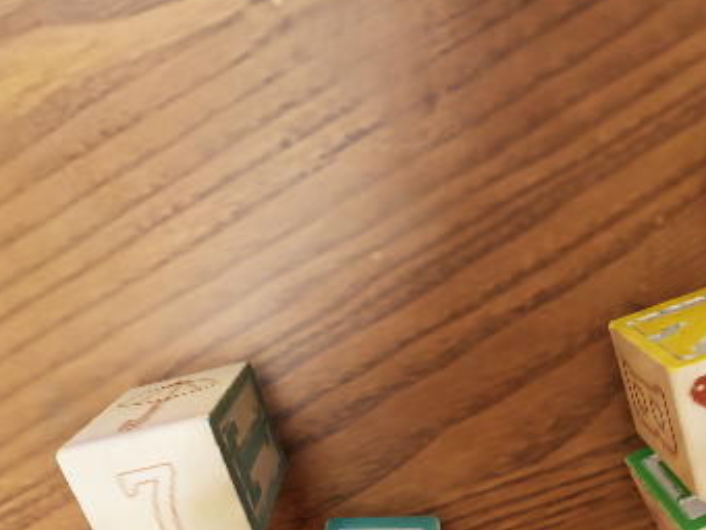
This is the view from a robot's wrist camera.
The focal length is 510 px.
Q1. What depth does the camera see the point at column 283, row 260 at?
A1. 11.7 centimeters or so.

Q2. How far apart, point to point, are the point at column 690, row 183 and the point at column 578, row 63?
A2. Around 3.5 centimeters, point to point.

Q3. Compute the depth of the point at column 690, row 183 in camera coordinates.
A3. I'd say 10.7 centimeters.

Q4. Work out which of the point at column 98, row 113 and the point at column 677, row 518 is closer to the camera.
A4. The point at column 677, row 518.

Q5. distance camera the point at column 322, row 71
A5. The point at column 322, row 71 sits about 11.0 centimeters away.

